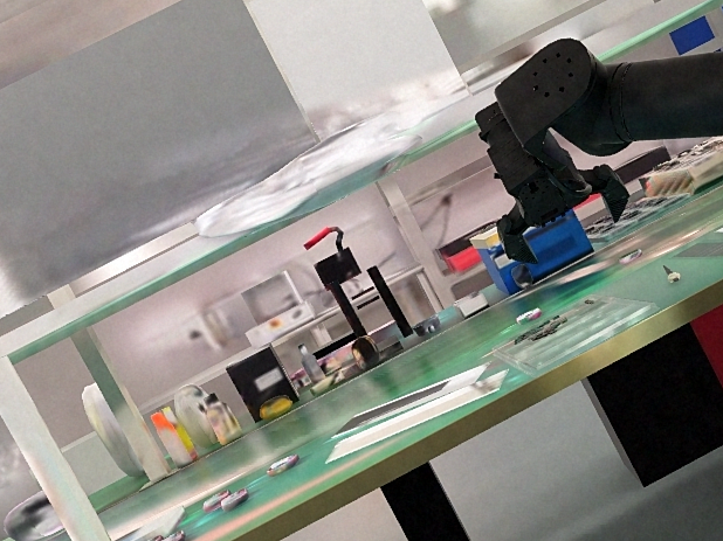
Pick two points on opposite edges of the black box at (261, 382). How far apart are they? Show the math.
Actual size ≈ 11.9 cm
Edge pixels: (239, 395), (285, 370)
Size in pixels = sqrt((285 - 239)^2 + (395 - 370)^2) = 52 px
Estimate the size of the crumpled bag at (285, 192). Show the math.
Actual size ≈ 35.0 cm
Edge pixels: (200, 235), (392, 139)
Size in pixels = sqrt((392 - 200)^2 + (235 - 139)^2) = 215 px
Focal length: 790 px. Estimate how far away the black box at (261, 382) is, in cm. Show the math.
Distance from the camera = focal length * actual size / size in pixels = 790 * 11.9 / 52 = 180.8 cm
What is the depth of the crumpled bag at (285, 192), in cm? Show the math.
Distance from the camera = focal length * actual size / size in pixels = 790 * 35.0 / 215 = 128.6 cm
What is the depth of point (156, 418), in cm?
175.2
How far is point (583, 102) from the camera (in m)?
0.725
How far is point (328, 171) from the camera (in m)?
1.299
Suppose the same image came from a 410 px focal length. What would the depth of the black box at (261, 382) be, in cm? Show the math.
Distance from the camera = focal length * actual size / size in pixels = 410 * 11.9 / 52 = 93.8 cm
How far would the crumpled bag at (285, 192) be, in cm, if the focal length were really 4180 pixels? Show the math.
Distance from the camera = focal length * actual size / size in pixels = 4180 * 35.0 / 215 = 680.5 cm
